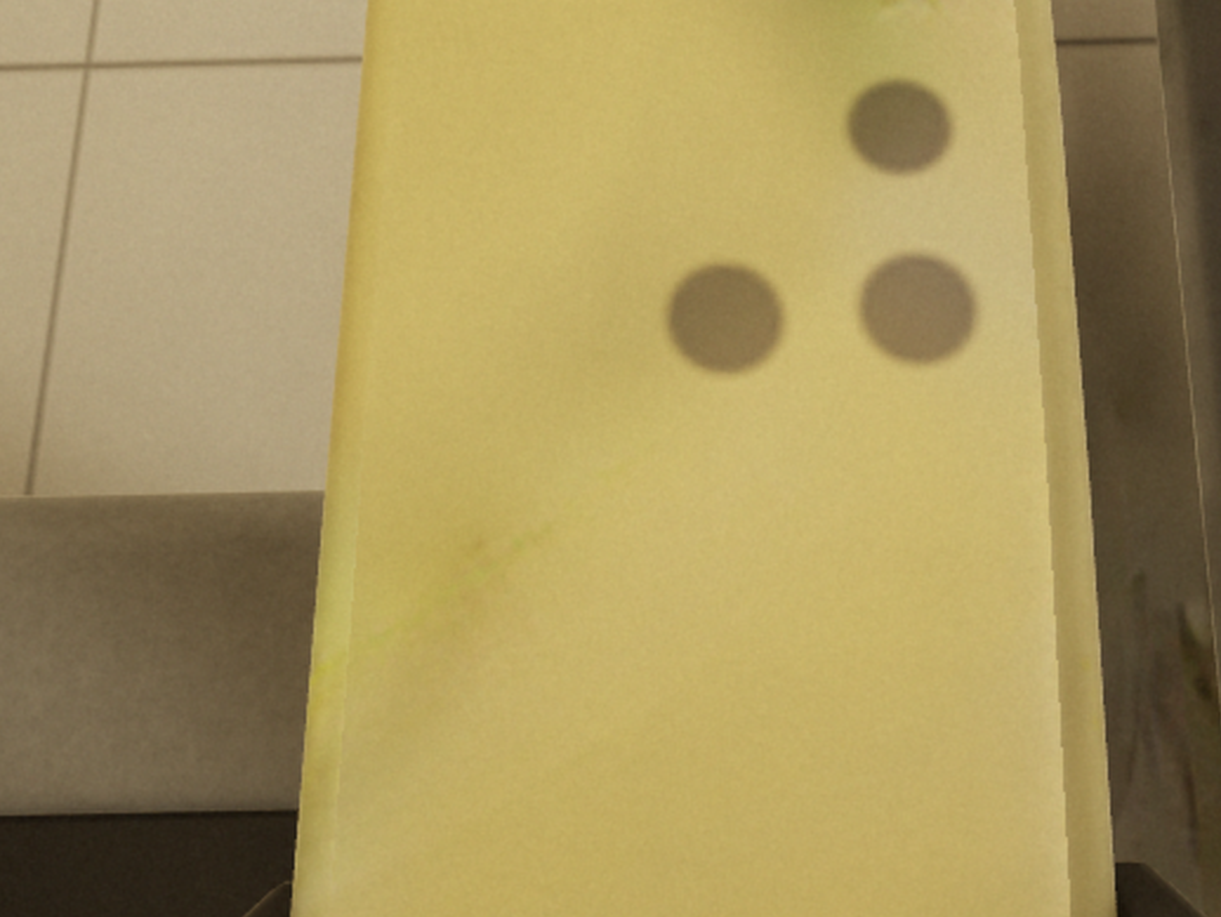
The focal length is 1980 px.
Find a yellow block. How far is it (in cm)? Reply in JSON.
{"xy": [644, 656], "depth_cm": 10.4}
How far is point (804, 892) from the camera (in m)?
0.099
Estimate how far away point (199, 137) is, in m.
1.097
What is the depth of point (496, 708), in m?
0.102
